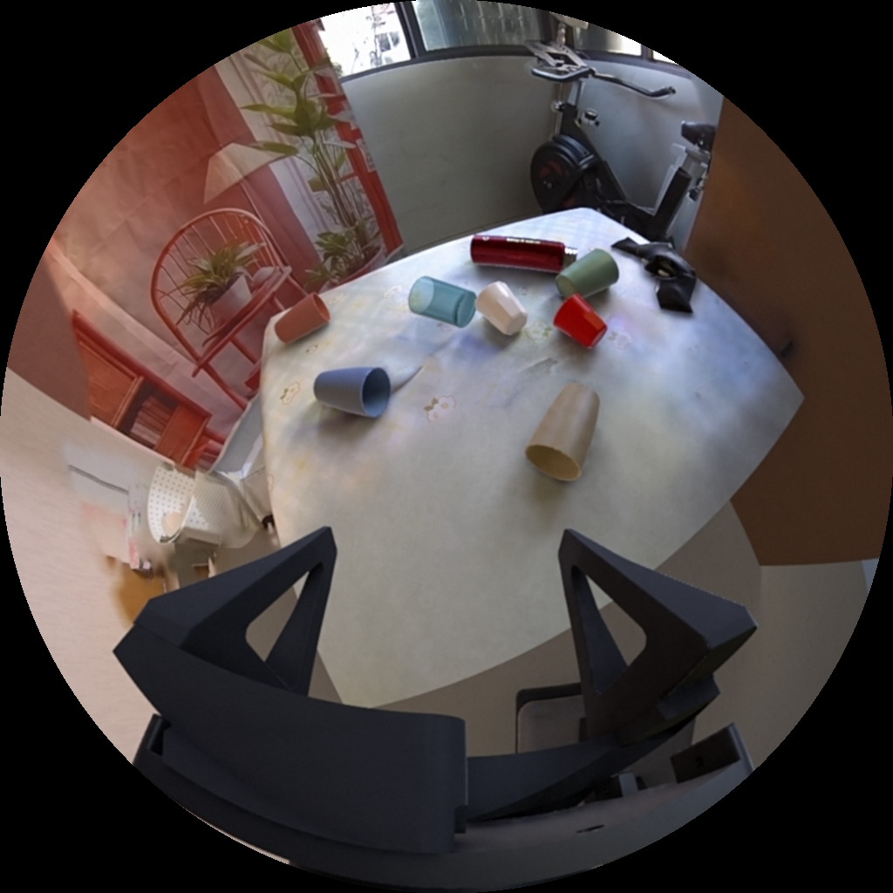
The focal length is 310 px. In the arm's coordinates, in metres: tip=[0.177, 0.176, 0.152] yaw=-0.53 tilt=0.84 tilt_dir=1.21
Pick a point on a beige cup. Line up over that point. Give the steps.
Beige cup: pixel (553, 437)
Going straight down, the gripper lands at: (488, 561)
Gap right in the image ≈ 0.076 m
Gap up in the image ≈ 0.120 m
Image right, in the arm's axes = (cos(yaw), sin(yaw)) = (cos(-0.53), sin(-0.53)) = (0.863, -0.506)
Image up, in the arm's axes = (-sin(yaw), cos(yaw)) = (0.506, 0.863)
Move = gap right × image right + gap up × image up = 0.076 × (0.863, -0.506) + 0.120 × (0.506, 0.863) = (0.126, 0.065) m
New position = tip + move = (0.177, 0.176) + (0.126, 0.065) = (0.303, 0.241) m
Length of the move = √(0.126² + 0.065²) = 0.142 m
Lined up before the move (within 0.02 m)? 0.142 ≥ 0.02, so no
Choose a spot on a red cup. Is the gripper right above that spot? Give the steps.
Red cup: pixel (583, 331)
Going straight down, the gripper lands at: (488, 561)
Gap right in the image ≈ 0.153 m
Gap up in the image ≈ 0.293 m
Image right, in the arm's axes = (cos(yaw), sin(yaw)) = (cos(-0.53), sin(-0.53)) = (0.863, -0.506)
Image up, in the arm's axes = (-sin(yaw), cos(yaw)) = (0.506, 0.863)
Move = gap right × image right + gap up × image up = 0.153 × (0.863, -0.506) + 0.293 × (0.506, 0.863) = (0.280, 0.175) m
New position = tip + move = (0.177, 0.176) + (0.280, 0.175) = (0.457, 0.351) m
Length of the move = √(0.280² + 0.175²) = 0.330 m
Lined up (within 0.02 m)? 0.330 ≥ 0.02, so no
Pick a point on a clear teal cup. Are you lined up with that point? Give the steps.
Clear teal cup: pixel (439, 293)
Going straight down, the gripper lands at: (488, 561)
Gap right in the image ≈ -0.051 m
Gap up in the image ≈ 0.377 m
Image right, in the arm's axes = (cos(yaw), sin(yaw)) = (cos(-0.53), sin(-0.53)) = (0.863, -0.506)
Image up, in the arm's axes = (-sin(yaw), cos(yaw)) = (0.506, 0.863)
Move = gap right × image right + gap up × image up = -0.051 × (0.863, -0.506) + 0.377 × (0.506, 0.863) = (0.147, 0.351) m
New position = tip + move = (0.177, 0.176) + (0.147, 0.351) = (0.324, 0.527) m
Length of the move = √(0.147² + 0.351²) = 0.381 m
Lined up (within 0.02 m)? 0.381 ≥ 0.02, so no
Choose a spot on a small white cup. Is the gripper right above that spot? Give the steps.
Small white cup: pixel (493, 300)
Going straight down, the gripper lands at: (488, 561)
Gap right in the image ≈ 0.029 m
Gap up in the image ≈ 0.356 m
Image right, in the arm's axes = (cos(yaw), sin(yaw)) = (cos(-0.53), sin(-0.53)) = (0.863, -0.506)
Image up, in the arm's axes = (-sin(yaw), cos(yaw)) = (0.506, 0.863)
Move = gap right × image right + gap up × image up = 0.029 × (0.863, -0.506) + 0.356 × (0.506, 0.863) = (0.205, 0.293) m
New position = tip + move = (0.177, 0.176) + (0.205, 0.293) = (0.382, 0.469) m
Length of the move = √(0.205² + 0.293²) = 0.358 m
Lined up (within 0.02 m)? 0.358 ≥ 0.02, so no
